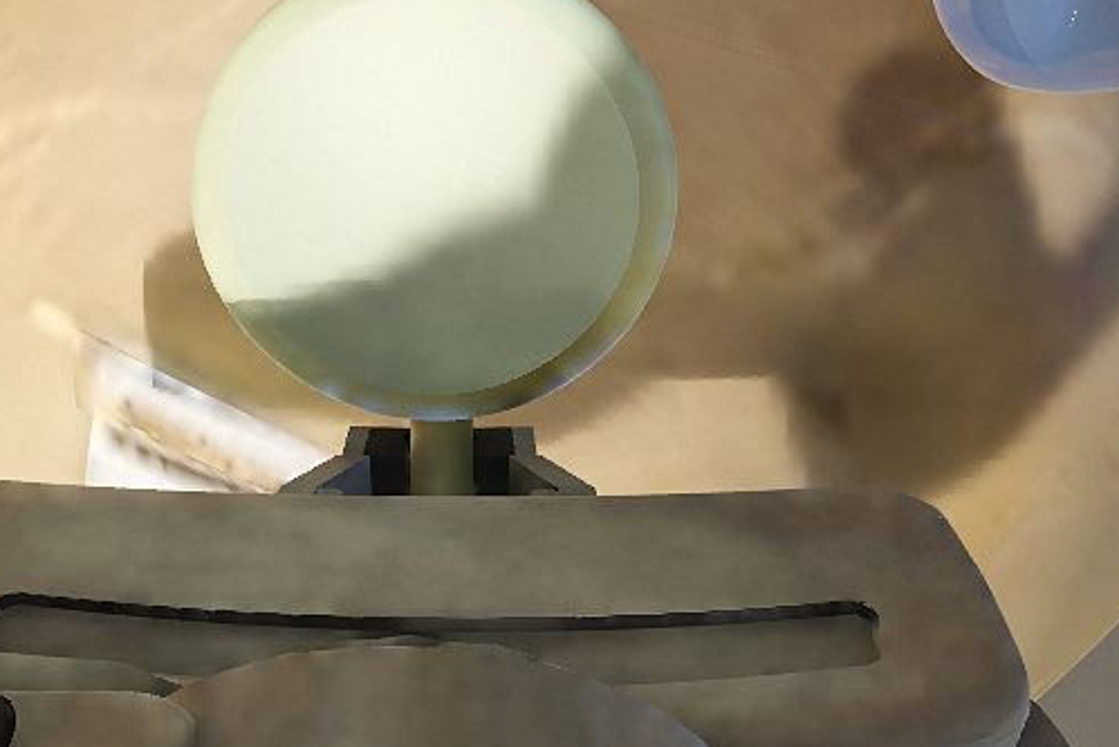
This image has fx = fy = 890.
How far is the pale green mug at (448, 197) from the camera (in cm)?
17.7
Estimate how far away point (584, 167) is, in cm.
17.0
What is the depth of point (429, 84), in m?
0.164
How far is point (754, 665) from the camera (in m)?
0.122
